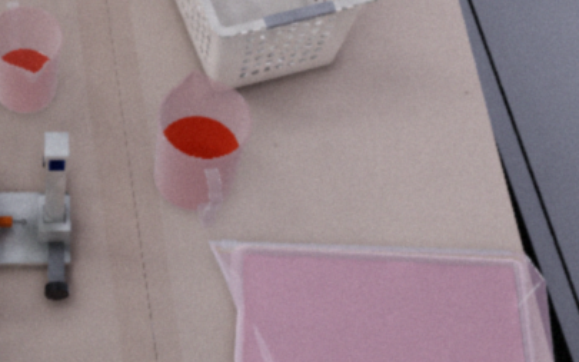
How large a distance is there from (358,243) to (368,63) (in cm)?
22.4

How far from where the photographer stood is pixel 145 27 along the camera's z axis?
178.1 cm

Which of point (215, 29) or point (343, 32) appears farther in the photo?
point (343, 32)

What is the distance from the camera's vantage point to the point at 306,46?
1731mm

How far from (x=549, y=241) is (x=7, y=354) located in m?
0.814

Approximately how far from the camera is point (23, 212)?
163.9 cm

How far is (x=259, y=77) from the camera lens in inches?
69.12

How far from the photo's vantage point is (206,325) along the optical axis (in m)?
1.617

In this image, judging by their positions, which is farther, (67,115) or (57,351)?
(67,115)

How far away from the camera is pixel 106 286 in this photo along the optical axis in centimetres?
162.2

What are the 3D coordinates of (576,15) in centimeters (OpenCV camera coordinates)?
(39.8, -23.0, 228.5)

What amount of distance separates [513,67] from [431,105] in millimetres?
471

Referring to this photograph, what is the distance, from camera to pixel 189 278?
164.0cm

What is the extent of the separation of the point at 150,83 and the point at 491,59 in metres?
0.648

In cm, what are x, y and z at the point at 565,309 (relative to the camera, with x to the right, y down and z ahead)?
(34.6, 16.2, 206.2)

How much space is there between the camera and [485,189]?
1.742 meters

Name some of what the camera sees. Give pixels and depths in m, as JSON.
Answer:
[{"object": "pillar", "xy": [55, 162], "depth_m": 1.514}, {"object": "large clear cup", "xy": [215, 149], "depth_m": 1.658}, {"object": "white plastic basket", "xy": [235, 12], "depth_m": 1.803}, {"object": "small clear cup", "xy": [30, 45], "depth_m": 1.708}]
